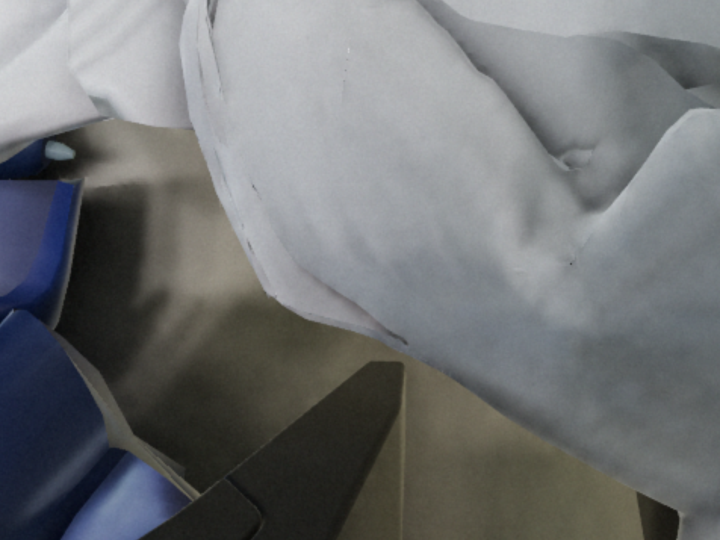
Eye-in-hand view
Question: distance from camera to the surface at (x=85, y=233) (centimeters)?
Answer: Close to 15.7 centimeters.

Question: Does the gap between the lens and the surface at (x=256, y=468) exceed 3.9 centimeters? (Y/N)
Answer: Y

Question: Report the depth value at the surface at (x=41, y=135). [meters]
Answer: Estimated at 0.070 meters.

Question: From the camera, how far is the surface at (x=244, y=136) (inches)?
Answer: Close to 2.3 inches.

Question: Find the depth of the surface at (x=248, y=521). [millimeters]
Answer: About 69 millimeters from the camera.

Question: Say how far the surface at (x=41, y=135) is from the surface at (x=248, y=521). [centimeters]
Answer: It comes to 3.0 centimeters.

